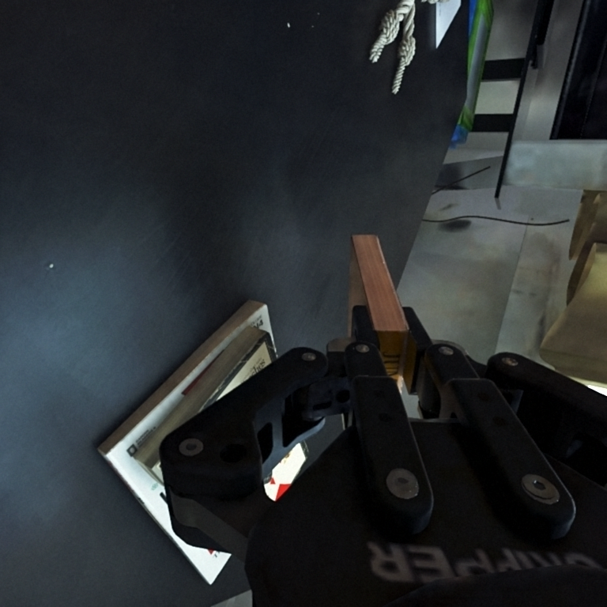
Find the depth of the white book at pixel (152, 411). Reply in plain English.
Answer:
Close to 8.1 in.
Measure the cream rope at pixel (409, 47) to the white book at pixel (152, 411), straight line. Reply in plain English.
Answer:
~16.9 in
how far is it the spot at (301, 273) to the white paper flyer at pixel (442, 13)
Reply in plain English.
Answer:
I'd say 17.6 in.
I want to know how far the spot at (367, 469) is from the spot at (326, 294). Reply in plain English.
Answer:
It's about 12.5 in.
I need to know which is nearer the camera, the spot at (367, 469) or the cream rope at pixel (409, 47). Reply in plain English.
Answer:
Closer: the spot at (367, 469)
